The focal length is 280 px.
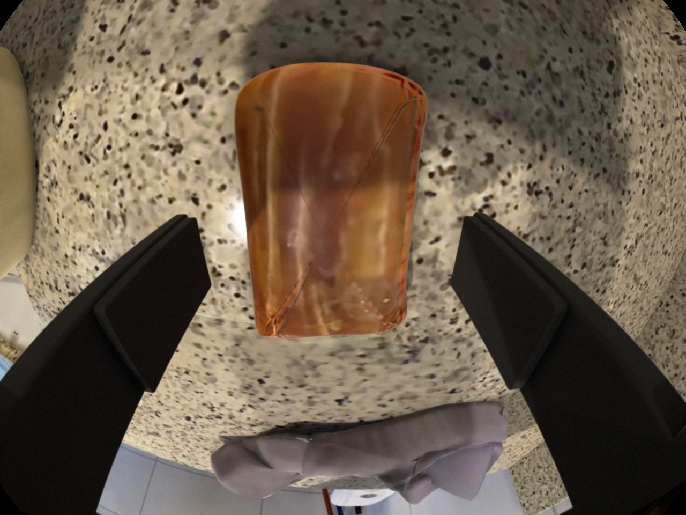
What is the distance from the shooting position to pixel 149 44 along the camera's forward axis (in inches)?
2.94

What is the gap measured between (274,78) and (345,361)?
5.69 inches

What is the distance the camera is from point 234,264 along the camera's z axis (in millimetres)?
125

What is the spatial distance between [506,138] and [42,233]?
269 millimetres

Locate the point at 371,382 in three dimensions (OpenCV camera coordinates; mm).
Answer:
(18, 80, 168)

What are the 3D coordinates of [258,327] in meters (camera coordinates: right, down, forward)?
(-0.036, 0.030, 0.113)

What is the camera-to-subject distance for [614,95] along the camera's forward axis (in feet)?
0.278

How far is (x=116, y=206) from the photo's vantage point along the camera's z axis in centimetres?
10.7

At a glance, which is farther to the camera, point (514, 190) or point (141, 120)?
point (514, 190)

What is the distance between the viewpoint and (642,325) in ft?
0.587

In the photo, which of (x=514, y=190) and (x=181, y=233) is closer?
(x=181, y=233)

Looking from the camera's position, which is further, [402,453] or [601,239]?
[402,453]

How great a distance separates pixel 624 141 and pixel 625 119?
0.013 metres

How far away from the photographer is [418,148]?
0.084 metres

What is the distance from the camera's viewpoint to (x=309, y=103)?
72 millimetres

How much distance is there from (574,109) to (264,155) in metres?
0.143

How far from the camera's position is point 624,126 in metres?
0.092

